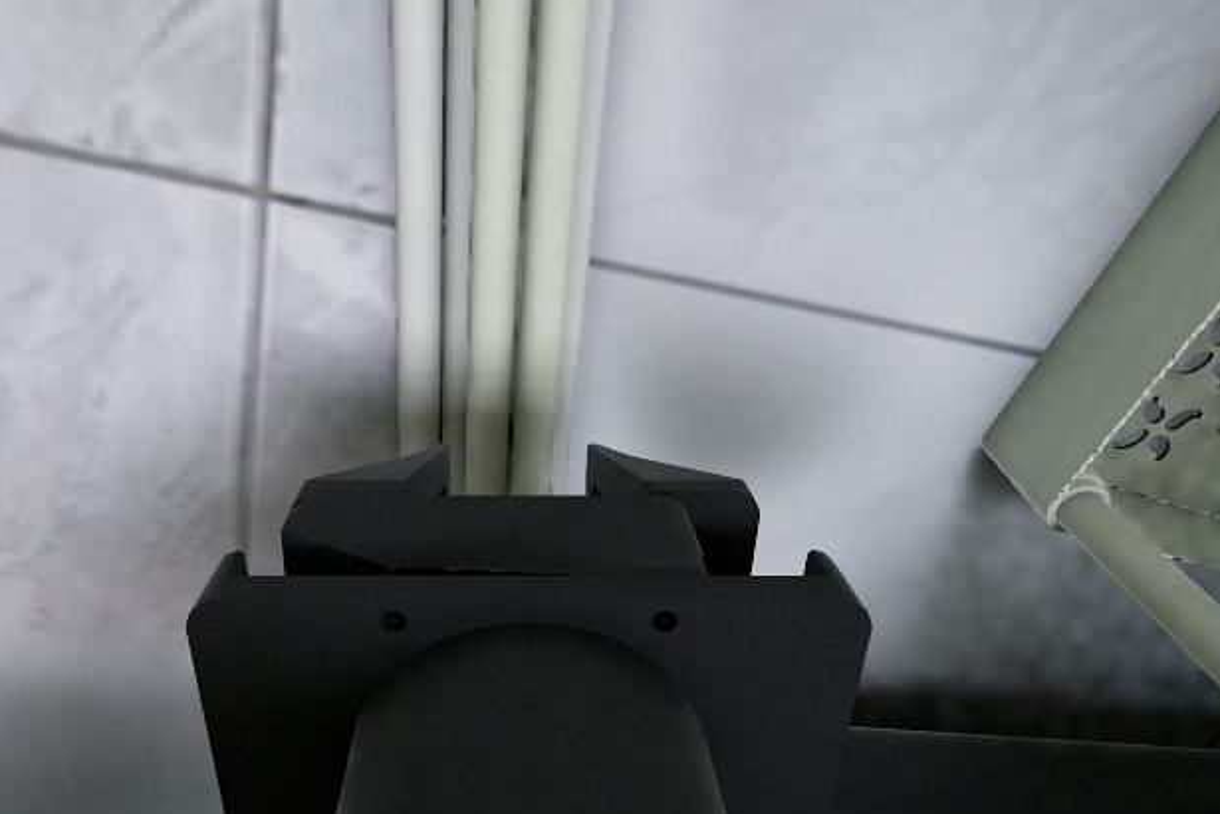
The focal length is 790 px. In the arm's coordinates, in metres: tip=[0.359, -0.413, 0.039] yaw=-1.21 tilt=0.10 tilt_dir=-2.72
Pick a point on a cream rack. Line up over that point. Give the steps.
Cream rack: at (1177, 261)
Where the gripper would land: (514, 357)
Offset right in the image: about 0.211 m
Offset up in the image: about 0.040 m
Image right, in the arm's axes = (cos(yaw), sin(yaw)) = (cos(-1.21), sin(-1.21)) = (0.353, -0.936)
Image up, in the arm's axes = (-sin(yaw), cos(yaw)) = (0.936, 0.353)
Move = offset right * image right + offset up * image up = 0.211 * (0.353, -0.936) + 0.040 * (0.936, 0.353) = (0.112, -0.183) m
New position = tip + move = (0.359, -0.413) + (0.112, -0.183) = (0.471, -0.596) m
Distance to move = sqrt(0.112^2 + (-0.183)^2) = 0.215 m
Lined up before moving (within 0.02 m)? 0.215 >= 0.02, so no
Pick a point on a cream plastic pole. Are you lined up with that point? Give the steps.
Cream plastic pole: at (500, 227)
Where the gripper would land: (514, 357)
Offset right in the image: about -0.004 m
Offset up in the image: about 0.051 m
Image right, in the arm's axes = (cos(yaw), sin(yaw)) = (cos(-1.21), sin(-1.21)) = (0.353, -0.936)
Image up, in the arm's axes = (-sin(yaw), cos(yaw)) = (0.936, 0.353)
Move = offset right * image right + offset up * image up = -0.004 * (0.353, -0.936) + 0.051 * (0.936, 0.353) = (0.046, 0.022) m
New position = tip + move = (0.359, -0.413) + (0.046, 0.022) = (0.405, -0.391) m
Distance to move = sqrt(0.046^2 + 0.022^2) = 0.051 m
Lined up (within 0.02 m)? 0.051 >= 0.02, so no
